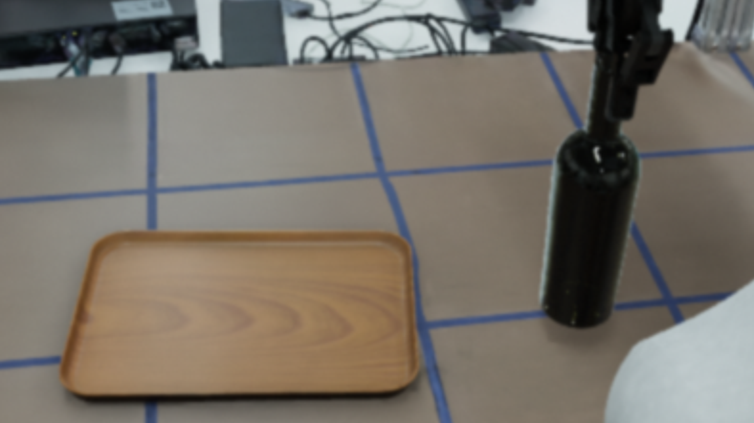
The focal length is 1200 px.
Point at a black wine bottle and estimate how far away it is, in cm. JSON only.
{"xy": [592, 190], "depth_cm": 95.6}
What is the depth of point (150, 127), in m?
1.34
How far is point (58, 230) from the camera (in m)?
1.19
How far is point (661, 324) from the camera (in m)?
1.13
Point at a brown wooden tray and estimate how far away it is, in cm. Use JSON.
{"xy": [150, 326], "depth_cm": 108.0}
